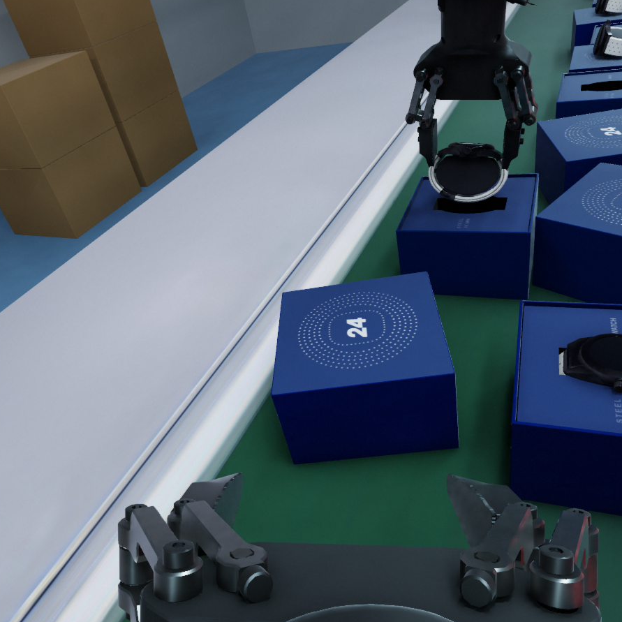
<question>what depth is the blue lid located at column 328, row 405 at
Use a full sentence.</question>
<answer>The distance between the lens and the blue lid located at column 328, row 405 is 38.6 cm.</answer>
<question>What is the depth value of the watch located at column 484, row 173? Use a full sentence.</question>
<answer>From where the picture was taken, the watch located at column 484, row 173 is about 52.4 cm away.</answer>
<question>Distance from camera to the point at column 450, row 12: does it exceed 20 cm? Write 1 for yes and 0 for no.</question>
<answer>1</answer>
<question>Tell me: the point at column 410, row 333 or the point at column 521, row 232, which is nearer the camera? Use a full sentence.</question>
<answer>For the point at column 410, row 333 versus the point at column 521, row 232, closer to the camera is the point at column 410, row 333.</answer>
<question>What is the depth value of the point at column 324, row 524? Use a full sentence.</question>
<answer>The z-distance from the camera to the point at column 324, row 524 is 38.1 cm.</answer>
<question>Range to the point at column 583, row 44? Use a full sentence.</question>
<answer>Along the camera's viewing axis, the point at column 583, row 44 is 100.3 cm out.</answer>
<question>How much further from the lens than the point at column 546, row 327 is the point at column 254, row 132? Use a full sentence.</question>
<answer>Along the viewing axis, the point at column 254, row 132 lies beyond the point at column 546, row 327 by 70.3 cm.</answer>
